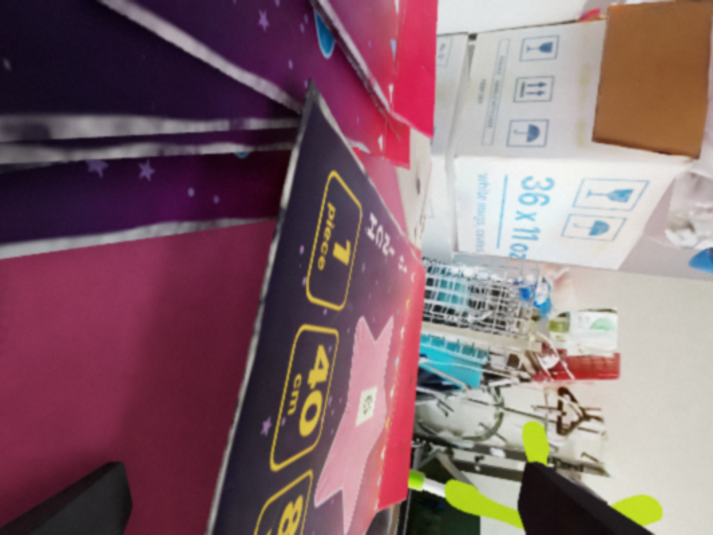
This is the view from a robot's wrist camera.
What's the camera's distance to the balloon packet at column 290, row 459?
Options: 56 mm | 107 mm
107 mm
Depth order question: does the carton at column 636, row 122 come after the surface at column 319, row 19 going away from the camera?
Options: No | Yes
Yes
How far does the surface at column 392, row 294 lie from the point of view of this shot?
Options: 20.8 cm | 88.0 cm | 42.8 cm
20.8 cm
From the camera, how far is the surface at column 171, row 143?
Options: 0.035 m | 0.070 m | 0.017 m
0.070 m
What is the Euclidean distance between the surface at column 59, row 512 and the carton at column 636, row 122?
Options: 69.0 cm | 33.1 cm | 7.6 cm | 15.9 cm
69.0 cm
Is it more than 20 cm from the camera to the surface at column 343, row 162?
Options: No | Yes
No
